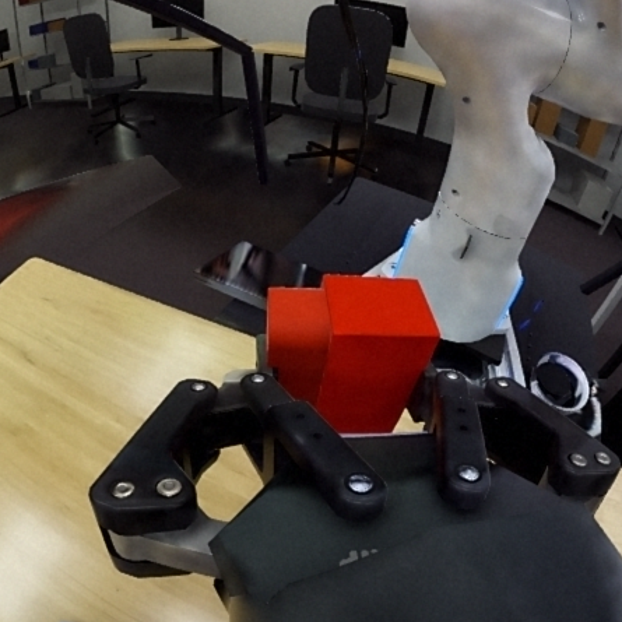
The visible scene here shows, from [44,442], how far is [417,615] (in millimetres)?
348

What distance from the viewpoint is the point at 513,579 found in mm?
33

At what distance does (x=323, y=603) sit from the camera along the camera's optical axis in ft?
0.13

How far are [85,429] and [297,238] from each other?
47.6 centimetres

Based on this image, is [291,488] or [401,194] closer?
[291,488]

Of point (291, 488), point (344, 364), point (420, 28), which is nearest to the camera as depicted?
point (291, 488)

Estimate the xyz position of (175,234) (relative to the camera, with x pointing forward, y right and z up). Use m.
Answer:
(1.839, -0.660, 0.386)

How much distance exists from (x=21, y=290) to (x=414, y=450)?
1.610 feet

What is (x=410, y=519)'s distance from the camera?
0.237 ft

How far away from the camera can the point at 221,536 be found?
0.215ft

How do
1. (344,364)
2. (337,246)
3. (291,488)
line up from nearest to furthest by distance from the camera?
(291,488)
(344,364)
(337,246)

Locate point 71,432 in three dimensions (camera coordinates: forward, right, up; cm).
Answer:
(28.3, -20.4, -10.4)

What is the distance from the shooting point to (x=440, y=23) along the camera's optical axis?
242mm

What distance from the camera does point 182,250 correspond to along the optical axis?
5.730ft

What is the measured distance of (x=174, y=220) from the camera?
193.0 centimetres

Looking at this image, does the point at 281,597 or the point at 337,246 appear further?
the point at 337,246

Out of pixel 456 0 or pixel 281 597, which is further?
pixel 456 0

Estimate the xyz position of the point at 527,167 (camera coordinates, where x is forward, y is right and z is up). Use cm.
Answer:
(30.4, 19.7, 12.9)

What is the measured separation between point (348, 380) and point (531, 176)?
11.56 inches

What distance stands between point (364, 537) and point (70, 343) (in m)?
0.38

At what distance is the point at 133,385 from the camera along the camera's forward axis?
32.9 cm

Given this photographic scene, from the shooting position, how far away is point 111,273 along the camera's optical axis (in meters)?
1.58

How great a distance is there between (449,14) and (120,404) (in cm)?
42.5
